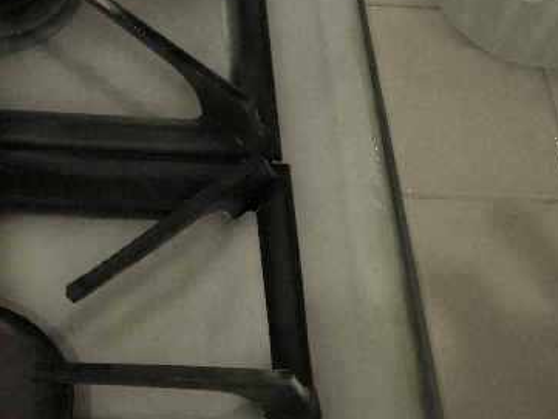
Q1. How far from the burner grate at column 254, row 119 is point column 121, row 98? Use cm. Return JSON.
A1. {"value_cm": 7.0}

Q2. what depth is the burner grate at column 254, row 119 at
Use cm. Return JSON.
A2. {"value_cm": 53.6}

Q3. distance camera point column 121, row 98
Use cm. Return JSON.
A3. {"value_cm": 57.0}

